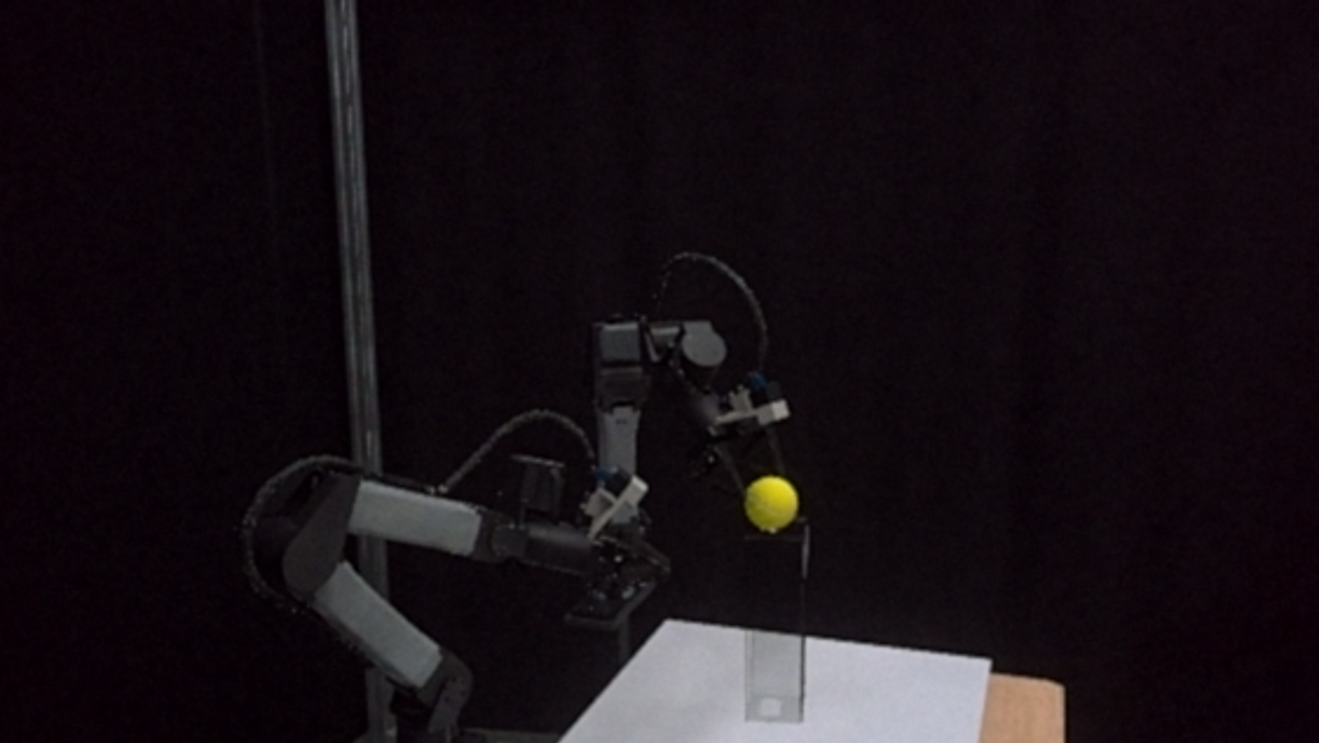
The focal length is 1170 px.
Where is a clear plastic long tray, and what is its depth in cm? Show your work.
Position in the image: (786, 598)
Edges: (745, 619), (805, 619)
Size in pixels = 805 - 745 = 60 px
Actual size ~ 7.7 cm
Depth = focal length * actual size / size in pixels = 1170 * 7.7 / 60 = 150.2 cm
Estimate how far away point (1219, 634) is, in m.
2.370
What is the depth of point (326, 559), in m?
1.198
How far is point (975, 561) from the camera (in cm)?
259.7
